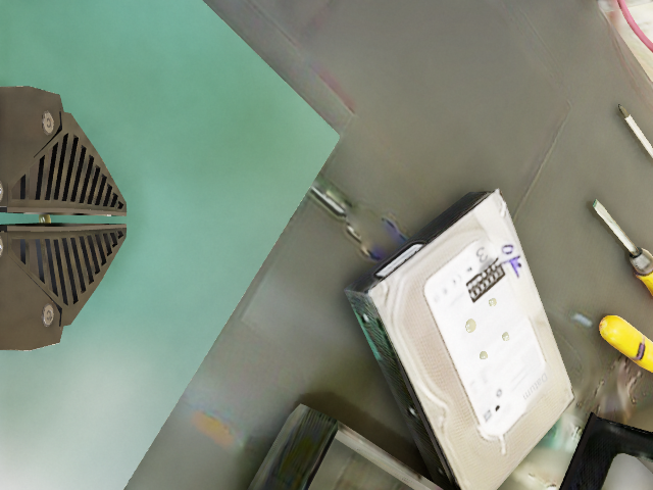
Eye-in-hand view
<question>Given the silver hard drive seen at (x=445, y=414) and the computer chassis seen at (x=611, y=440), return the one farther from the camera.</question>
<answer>The computer chassis</answer>
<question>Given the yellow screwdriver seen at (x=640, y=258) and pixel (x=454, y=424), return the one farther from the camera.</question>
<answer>The yellow screwdriver seen at (x=640, y=258)</answer>
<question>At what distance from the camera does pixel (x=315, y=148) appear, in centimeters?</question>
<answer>30 centimeters</answer>
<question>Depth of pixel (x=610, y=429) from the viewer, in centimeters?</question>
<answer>43 centimeters</answer>
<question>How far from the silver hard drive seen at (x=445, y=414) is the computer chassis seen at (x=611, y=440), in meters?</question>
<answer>0.16 meters</answer>
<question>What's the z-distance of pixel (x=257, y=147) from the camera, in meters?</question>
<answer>0.28 meters</answer>
